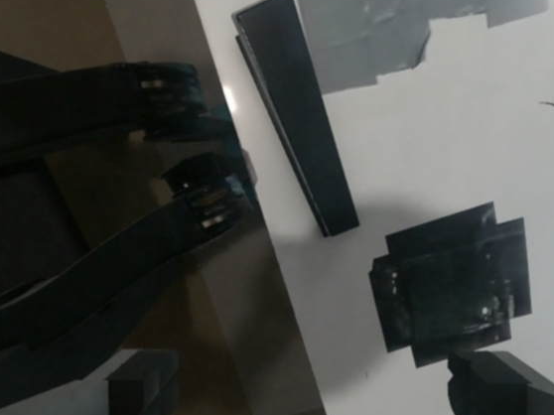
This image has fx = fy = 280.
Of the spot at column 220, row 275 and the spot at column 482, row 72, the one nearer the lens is the spot at column 482, row 72.
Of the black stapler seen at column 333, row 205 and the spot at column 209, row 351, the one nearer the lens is the black stapler seen at column 333, row 205.
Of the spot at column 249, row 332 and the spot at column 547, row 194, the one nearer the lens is the spot at column 547, row 194.
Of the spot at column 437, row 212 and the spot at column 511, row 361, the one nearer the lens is the spot at column 511, row 361.
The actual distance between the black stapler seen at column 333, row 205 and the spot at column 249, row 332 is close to 104.9 centimeters.
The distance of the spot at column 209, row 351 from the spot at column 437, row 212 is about 113.8 centimeters.
